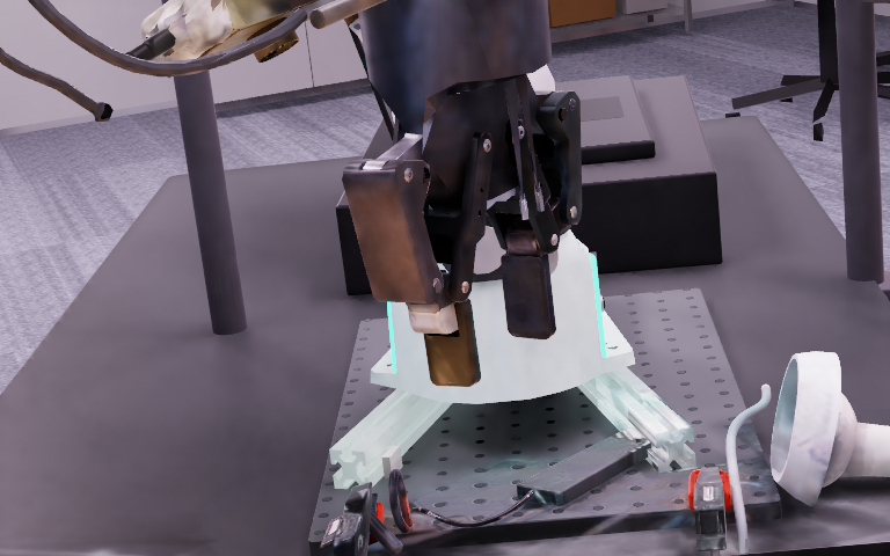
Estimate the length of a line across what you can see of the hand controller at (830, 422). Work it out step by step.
Real size ≈ 8.6 cm
Endpoints: (830, 352), (830, 483)
Size in pixels = 483 - 352 = 131 px
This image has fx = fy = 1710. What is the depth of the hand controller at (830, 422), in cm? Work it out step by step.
Depth = focal length * real size / size in pixels = 1710 * 8.6 / 131 = 112.3 cm
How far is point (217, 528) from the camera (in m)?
1.16
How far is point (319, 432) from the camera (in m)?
1.30
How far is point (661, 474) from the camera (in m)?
1.13
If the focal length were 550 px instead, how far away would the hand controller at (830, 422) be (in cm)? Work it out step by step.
Depth = focal length * real size / size in pixels = 550 * 8.6 / 131 = 36.1 cm
